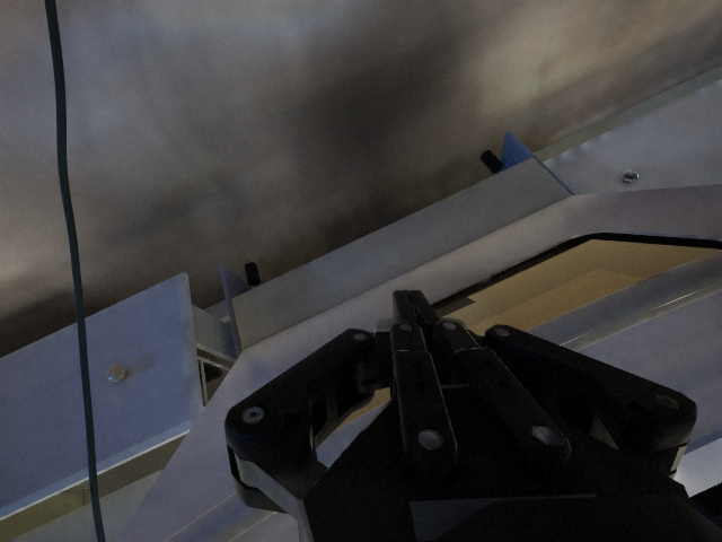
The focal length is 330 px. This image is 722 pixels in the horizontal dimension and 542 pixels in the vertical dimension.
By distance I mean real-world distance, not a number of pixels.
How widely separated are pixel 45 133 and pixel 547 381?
0.676m

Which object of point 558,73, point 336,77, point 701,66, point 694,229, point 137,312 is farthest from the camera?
point 701,66

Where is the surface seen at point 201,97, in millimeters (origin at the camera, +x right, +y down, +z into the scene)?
(-248, -269, 514)

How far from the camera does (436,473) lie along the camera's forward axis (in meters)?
0.069

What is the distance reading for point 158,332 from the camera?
0.584 m

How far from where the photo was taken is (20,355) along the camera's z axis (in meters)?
0.633

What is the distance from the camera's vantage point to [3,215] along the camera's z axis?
544mm

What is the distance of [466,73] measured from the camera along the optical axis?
652 mm

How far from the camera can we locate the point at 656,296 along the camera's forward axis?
18.3 cm

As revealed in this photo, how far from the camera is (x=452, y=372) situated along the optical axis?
110 mm

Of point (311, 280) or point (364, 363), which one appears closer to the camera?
point (364, 363)

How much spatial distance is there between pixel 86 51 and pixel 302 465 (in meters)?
0.582

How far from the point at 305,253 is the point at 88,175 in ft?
1.585

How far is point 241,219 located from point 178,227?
126 millimetres

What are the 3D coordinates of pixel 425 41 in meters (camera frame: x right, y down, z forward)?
(0.112, -0.397, 0.572)

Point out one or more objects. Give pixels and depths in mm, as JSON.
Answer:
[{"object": "long grey panel", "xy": [288, 291], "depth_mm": 690}]

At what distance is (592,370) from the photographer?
0.102 m

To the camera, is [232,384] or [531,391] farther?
[232,384]
